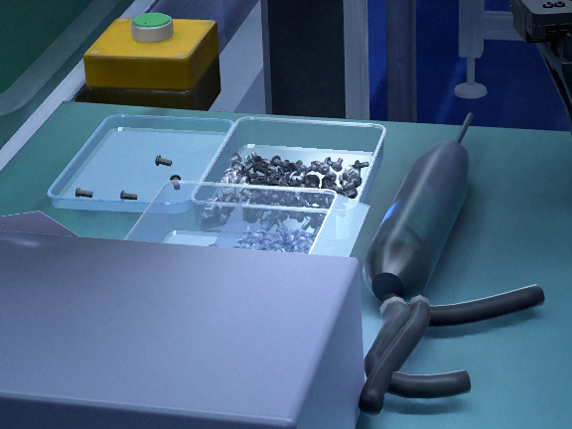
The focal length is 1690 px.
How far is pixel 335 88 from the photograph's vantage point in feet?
4.164

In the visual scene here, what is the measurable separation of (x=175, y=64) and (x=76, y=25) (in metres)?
0.166

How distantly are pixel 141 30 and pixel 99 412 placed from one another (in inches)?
20.27

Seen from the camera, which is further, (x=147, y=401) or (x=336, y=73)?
(x=336, y=73)

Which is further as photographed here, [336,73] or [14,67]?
[336,73]

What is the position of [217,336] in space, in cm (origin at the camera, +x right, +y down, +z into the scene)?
(-2.8, 4.9, 68.4)

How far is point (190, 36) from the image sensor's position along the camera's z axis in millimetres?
1133

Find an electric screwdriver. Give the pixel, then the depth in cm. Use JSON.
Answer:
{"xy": [445, 185], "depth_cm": 89.9}

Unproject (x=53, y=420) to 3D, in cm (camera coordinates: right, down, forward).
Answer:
(-9.0, 8.0, 65.2)

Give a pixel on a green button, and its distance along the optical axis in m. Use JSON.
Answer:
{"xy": [148, 21], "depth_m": 1.126}

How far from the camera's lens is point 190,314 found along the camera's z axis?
0.700m

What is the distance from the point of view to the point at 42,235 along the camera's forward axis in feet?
2.519

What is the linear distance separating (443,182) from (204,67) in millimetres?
281

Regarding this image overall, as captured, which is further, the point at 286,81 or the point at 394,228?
the point at 286,81

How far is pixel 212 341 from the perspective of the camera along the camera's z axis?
0.681 metres

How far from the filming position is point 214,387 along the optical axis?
2.131 feet

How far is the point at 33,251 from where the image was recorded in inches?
29.70

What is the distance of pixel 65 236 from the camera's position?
0.766 meters

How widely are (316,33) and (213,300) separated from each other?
1.857 feet
